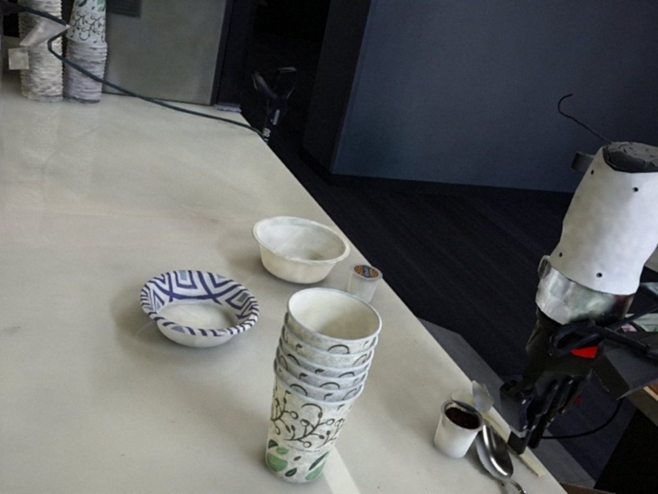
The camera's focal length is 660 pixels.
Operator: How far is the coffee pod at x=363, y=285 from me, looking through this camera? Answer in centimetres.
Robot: In this image, the depth of the coffee pod at x=363, y=285 is roughly 98.6 centimeters.
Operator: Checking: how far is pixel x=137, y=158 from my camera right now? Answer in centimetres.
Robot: The camera sees pixel x=137, y=158 at a depth of 132.1 centimeters.
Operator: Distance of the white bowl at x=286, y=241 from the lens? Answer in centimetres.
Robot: The estimated depth of the white bowl at x=286, y=241 from the camera is 109.3 centimeters.
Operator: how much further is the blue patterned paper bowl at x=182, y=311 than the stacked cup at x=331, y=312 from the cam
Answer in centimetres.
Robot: Behind the stacked cup at x=331, y=312, at a greater camera distance, sits the blue patterned paper bowl at x=182, y=311, by 22.4 centimeters.
